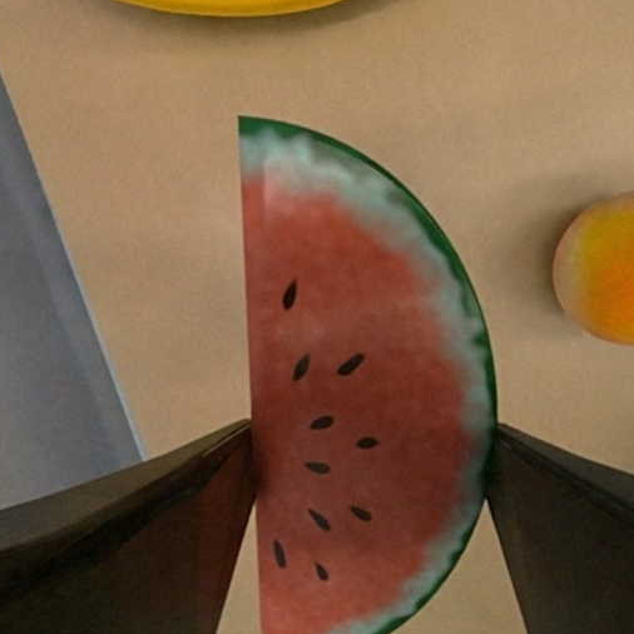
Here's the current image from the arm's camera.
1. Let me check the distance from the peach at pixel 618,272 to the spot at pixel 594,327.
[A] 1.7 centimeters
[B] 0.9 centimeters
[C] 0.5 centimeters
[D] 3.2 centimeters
D
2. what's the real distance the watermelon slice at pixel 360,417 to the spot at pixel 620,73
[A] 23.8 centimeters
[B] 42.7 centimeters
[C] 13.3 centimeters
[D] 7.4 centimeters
A
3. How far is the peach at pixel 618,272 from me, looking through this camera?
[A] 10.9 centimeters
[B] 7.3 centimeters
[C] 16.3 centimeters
C
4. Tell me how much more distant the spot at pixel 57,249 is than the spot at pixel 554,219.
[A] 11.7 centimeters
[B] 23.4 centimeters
A
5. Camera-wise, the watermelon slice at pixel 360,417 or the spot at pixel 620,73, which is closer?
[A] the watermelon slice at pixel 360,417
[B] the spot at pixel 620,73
A
